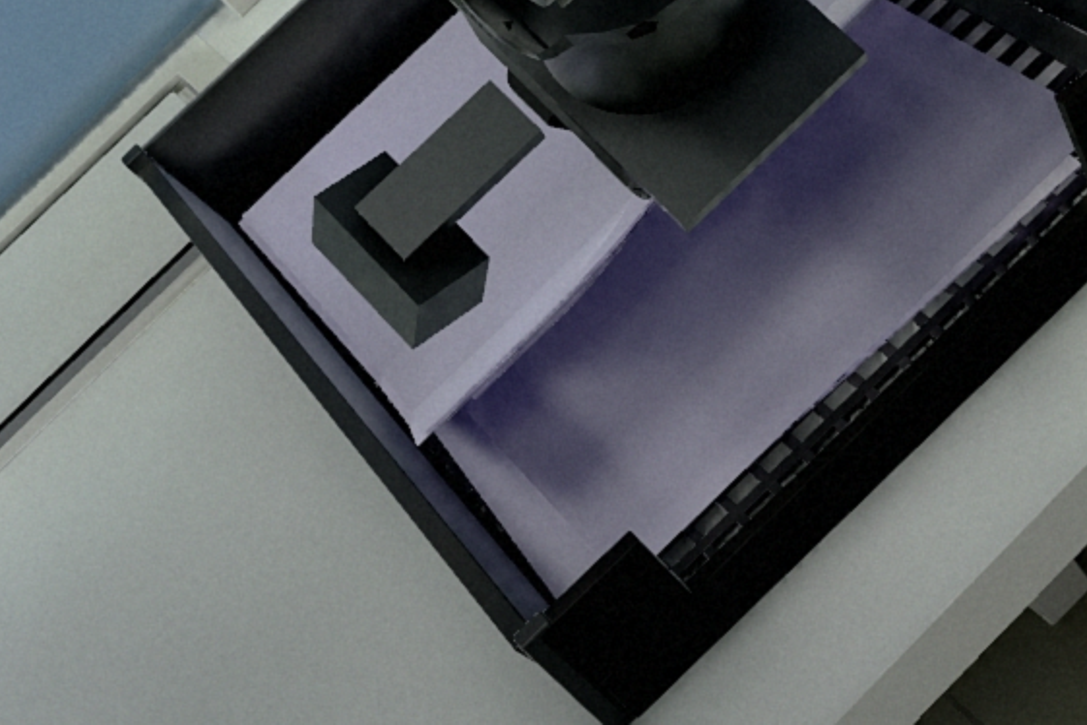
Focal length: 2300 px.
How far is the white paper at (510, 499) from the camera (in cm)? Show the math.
Physical span ≈ 1.6 cm
Edge pixels: (494, 515), (530, 481)
Span in pixels = √((530 - 494)² + (515 - 481)²) = 50 px
Distance from the camera = focal length · physical span / span in pixels = 2300 · 1.6 / 50 = 73.6 cm
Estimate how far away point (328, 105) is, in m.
0.97
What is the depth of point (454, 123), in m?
0.59
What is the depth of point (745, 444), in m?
0.72
